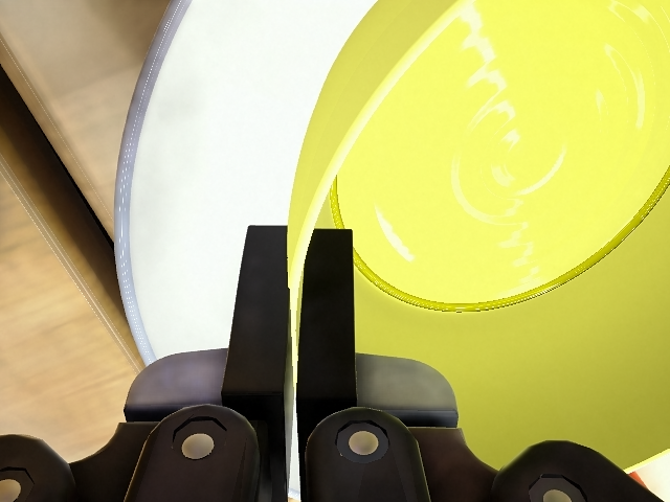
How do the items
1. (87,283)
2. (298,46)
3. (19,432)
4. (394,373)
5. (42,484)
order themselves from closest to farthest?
1. (42,484)
2. (394,373)
3. (298,46)
4. (87,283)
5. (19,432)

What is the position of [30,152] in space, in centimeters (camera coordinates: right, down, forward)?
(-8.3, -2.7, 19.6)

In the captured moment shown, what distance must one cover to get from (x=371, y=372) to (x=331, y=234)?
0.027 m

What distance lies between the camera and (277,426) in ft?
0.281

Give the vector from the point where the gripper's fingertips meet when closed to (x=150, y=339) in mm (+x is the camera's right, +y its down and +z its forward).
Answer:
(-28, 11, 12)

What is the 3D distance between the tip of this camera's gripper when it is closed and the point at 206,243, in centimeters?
3.9

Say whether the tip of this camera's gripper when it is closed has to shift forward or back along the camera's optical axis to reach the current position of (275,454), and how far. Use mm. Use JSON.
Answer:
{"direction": "back", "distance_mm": 29}

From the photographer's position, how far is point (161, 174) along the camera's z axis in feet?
0.407

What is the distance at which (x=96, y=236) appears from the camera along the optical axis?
0.228m

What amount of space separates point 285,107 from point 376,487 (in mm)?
111

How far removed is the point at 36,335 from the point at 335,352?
0.153 meters

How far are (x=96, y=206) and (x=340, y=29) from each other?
3.29 inches

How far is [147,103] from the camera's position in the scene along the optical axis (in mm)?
104

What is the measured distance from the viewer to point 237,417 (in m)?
0.075

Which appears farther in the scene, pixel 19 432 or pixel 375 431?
pixel 19 432

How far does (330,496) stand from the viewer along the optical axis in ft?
0.222

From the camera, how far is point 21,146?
190mm

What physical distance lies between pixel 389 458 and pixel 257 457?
0.013 metres

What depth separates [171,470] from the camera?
0.069 m

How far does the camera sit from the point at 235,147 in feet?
0.497

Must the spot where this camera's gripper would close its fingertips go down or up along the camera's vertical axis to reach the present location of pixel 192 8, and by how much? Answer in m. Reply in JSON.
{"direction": "up", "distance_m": 0.039}

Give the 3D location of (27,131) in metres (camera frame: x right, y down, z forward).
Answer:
(-0.086, -0.034, 0.200)

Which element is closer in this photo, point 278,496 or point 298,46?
point 278,496

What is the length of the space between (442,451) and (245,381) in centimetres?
2.4

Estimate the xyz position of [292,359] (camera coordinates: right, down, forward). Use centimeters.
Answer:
(-0.6, 1.6, 10.5)

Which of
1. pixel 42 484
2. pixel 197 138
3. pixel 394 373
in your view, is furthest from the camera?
pixel 197 138

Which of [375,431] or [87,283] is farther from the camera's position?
[87,283]
